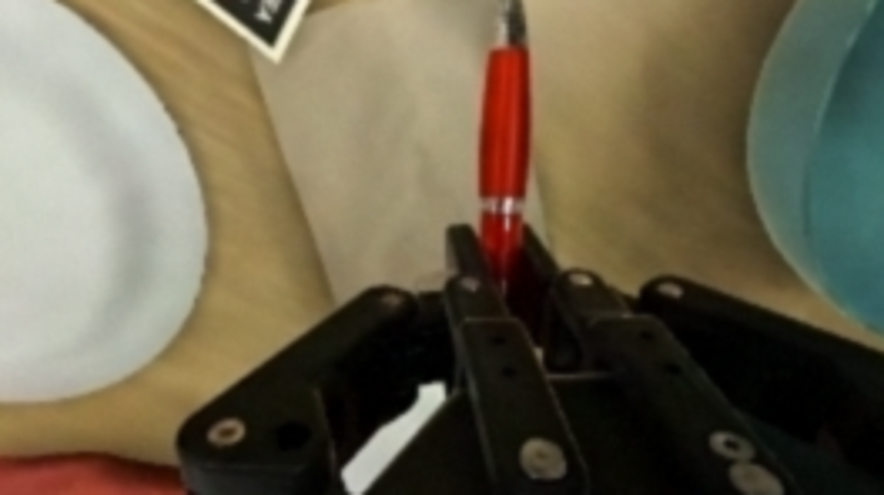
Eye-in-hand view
What lateral offset do the fingertips have to make up to be aligned with the white plate near <58, 172>? Answer: 15.2 cm left
how much further forward from fingertips to the white plate near <58, 172> Answer: around 5.7 cm
